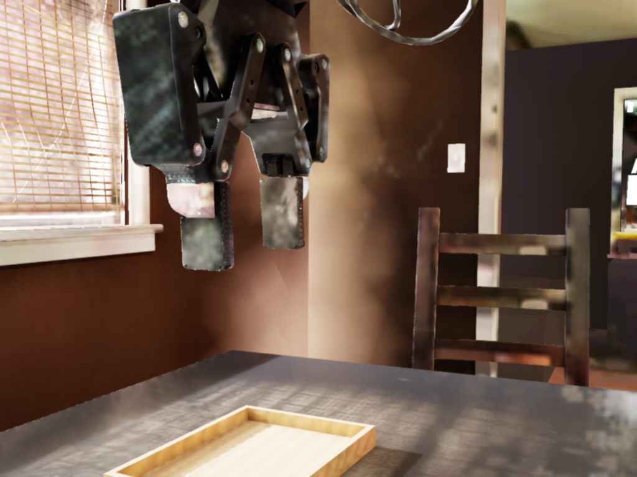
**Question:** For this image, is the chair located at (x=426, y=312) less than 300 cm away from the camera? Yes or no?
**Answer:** yes

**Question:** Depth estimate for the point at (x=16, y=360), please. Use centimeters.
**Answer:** 147.8 cm

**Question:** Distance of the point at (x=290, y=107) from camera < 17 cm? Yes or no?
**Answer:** no

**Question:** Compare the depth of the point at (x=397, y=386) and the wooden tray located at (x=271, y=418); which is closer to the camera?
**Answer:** the wooden tray located at (x=271, y=418)

